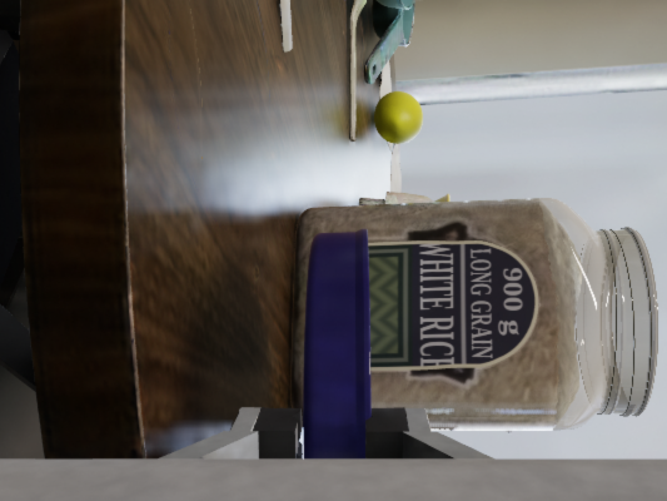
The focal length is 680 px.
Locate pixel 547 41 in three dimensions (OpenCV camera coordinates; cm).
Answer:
(56.5, -55.0, 178.7)

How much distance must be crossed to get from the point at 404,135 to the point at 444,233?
31.7cm

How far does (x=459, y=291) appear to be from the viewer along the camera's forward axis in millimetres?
284

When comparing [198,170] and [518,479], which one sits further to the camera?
[198,170]

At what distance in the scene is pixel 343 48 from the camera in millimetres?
461

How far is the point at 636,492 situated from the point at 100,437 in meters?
0.116

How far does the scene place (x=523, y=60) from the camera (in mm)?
1755

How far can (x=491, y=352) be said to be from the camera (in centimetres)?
27.5

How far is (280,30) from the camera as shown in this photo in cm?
29.6

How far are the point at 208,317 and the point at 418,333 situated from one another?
109mm

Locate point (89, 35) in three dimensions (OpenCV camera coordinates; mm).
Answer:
(-55, -48, 156)

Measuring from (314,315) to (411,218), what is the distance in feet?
0.456

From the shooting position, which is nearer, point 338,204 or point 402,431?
point 402,431

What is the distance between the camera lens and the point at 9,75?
0.835 meters

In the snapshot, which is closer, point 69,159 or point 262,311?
point 69,159

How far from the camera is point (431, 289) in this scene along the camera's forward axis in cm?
28.6

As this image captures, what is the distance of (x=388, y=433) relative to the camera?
149mm
